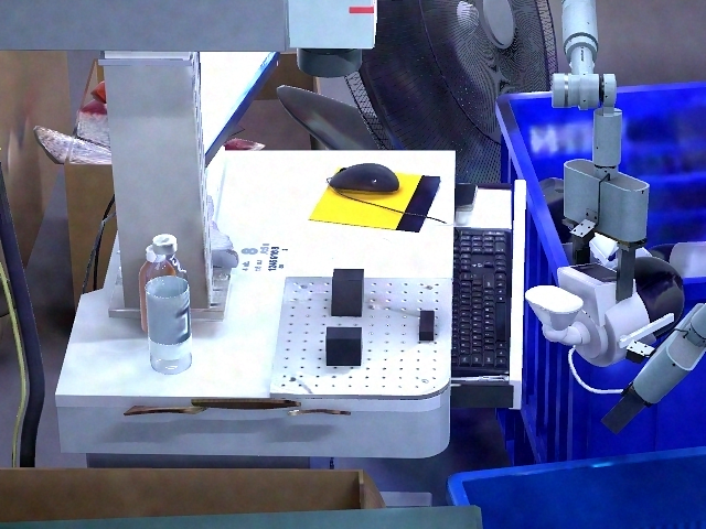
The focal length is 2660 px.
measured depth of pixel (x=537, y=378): 15.5 feet
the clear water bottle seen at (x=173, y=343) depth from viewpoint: 12.9 feet
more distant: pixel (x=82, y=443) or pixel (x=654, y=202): Pixel (x=654, y=202)
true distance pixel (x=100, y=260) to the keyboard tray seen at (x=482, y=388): 5.2 feet
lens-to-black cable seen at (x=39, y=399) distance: 13.1 feet
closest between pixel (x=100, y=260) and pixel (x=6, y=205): Pixel (x=6, y=205)
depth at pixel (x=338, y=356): 13.0 feet
